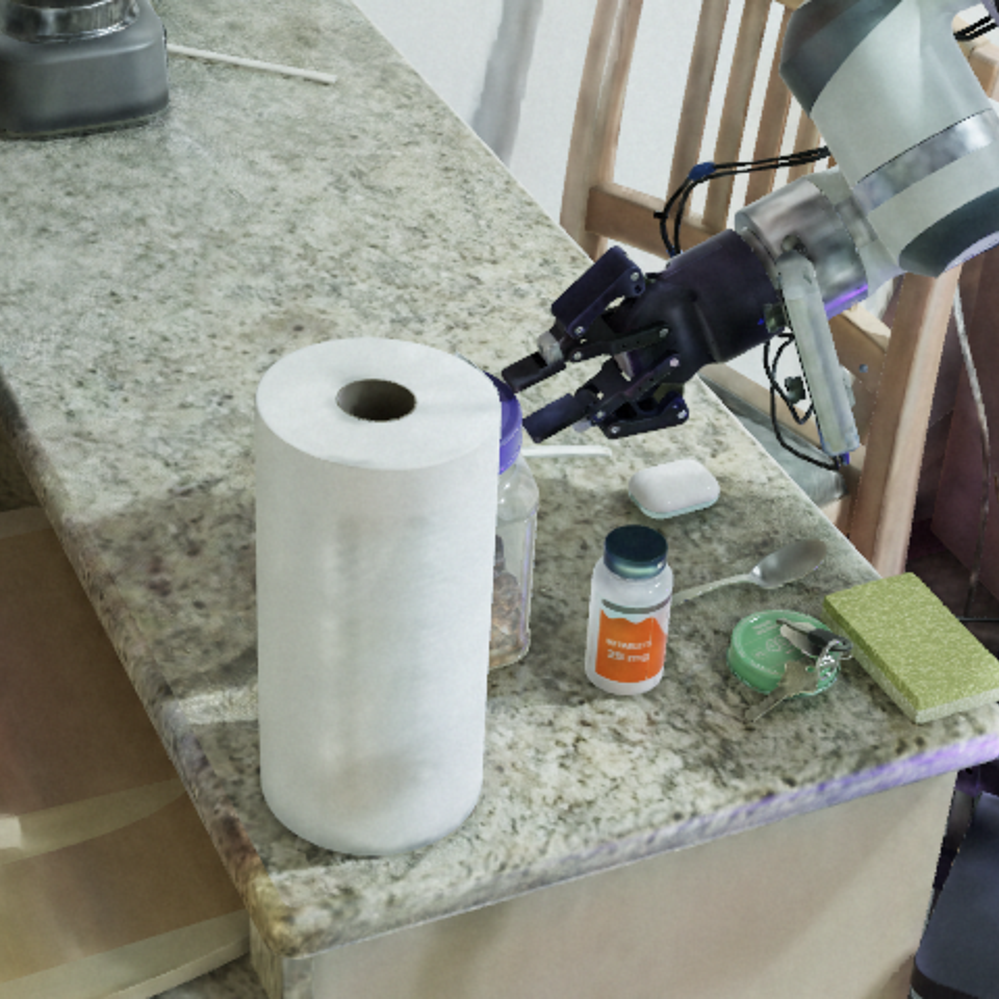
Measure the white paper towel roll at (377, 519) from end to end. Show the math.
Physical size ≈ 30.8 cm
Opposite edges: (377, 337), (377, 855)
Apparent size = 855 - 337 = 518 px
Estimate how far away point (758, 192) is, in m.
2.507
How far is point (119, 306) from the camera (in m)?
1.982
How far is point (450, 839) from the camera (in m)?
1.513
